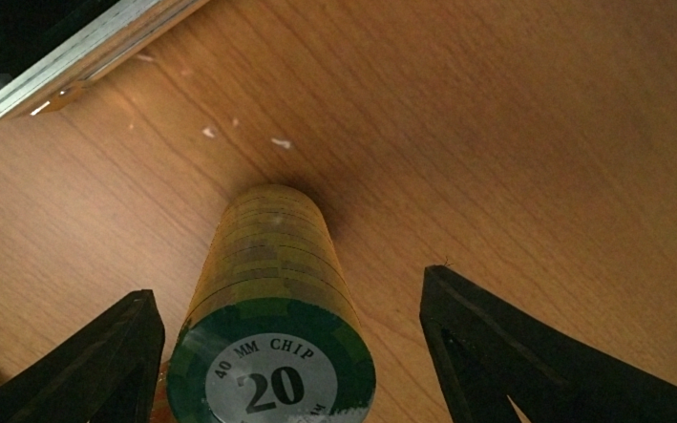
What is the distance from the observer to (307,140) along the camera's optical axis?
0.12 meters

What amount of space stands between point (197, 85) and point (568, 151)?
5.15 inches

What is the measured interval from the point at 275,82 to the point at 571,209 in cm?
11.8

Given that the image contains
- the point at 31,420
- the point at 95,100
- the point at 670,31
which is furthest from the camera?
the point at 670,31

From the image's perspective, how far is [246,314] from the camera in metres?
0.07

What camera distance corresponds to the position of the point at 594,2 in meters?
0.12

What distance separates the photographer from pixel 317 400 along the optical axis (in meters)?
0.07

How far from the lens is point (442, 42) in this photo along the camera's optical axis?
0.12 metres

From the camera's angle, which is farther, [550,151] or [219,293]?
[550,151]

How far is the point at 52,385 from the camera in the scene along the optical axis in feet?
0.17

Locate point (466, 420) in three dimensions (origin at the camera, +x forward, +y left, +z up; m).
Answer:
(0.088, -0.026, -0.043)

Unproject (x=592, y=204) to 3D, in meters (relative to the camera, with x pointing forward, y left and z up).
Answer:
(0.152, -0.091, 0.004)

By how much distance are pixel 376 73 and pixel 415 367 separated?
121 mm

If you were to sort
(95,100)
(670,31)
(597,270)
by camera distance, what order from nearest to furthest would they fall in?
(95,100) → (670,31) → (597,270)

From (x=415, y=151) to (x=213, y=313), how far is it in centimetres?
9.2

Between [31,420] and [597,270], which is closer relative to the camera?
[31,420]

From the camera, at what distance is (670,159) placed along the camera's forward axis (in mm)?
150

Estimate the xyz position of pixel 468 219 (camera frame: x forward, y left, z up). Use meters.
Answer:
(0.146, -0.046, -0.002)

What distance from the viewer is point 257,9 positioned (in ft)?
0.35

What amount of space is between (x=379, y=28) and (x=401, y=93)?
2.2 cm

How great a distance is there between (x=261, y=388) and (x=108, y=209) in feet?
0.29

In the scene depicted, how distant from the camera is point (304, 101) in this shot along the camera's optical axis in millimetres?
119

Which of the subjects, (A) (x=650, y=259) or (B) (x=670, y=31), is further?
(A) (x=650, y=259)
